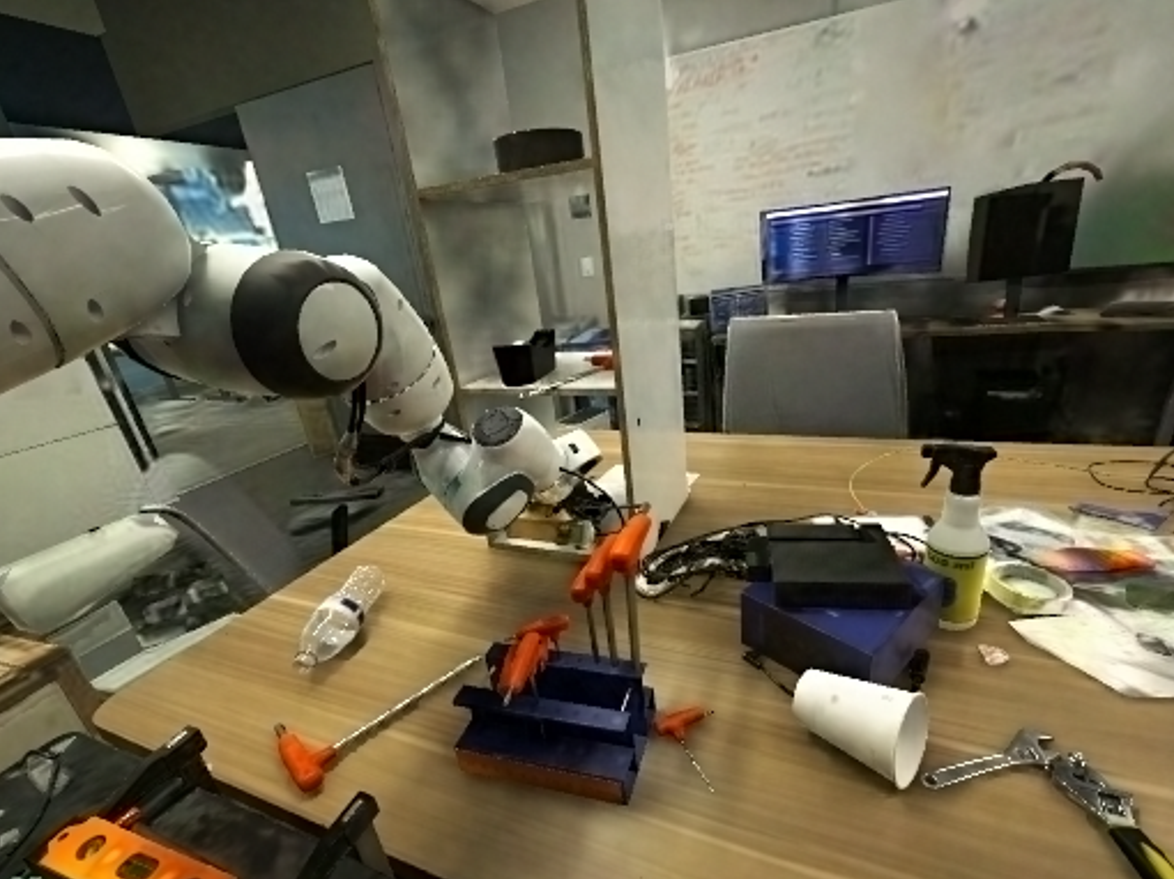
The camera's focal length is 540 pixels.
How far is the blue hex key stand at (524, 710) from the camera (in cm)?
58.9
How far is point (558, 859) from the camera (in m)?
0.490
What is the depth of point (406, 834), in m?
0.526
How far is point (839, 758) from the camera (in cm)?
55.5
